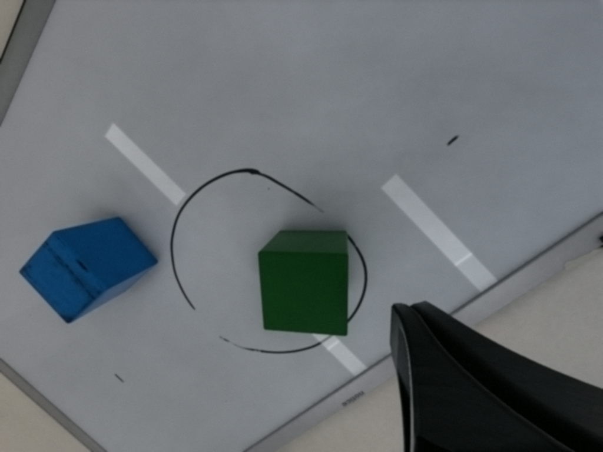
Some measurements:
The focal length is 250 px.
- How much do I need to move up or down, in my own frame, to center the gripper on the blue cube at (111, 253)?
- 0.4 cm up
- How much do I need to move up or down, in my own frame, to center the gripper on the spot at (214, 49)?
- 13.5 cm up
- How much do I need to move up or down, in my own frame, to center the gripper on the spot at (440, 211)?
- 3.4 cm up
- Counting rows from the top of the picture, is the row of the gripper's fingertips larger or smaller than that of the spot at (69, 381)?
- smaller
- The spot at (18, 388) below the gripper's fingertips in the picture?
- yes
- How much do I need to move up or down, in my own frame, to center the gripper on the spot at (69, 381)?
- 15.4 cm down
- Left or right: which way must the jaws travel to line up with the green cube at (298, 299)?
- left
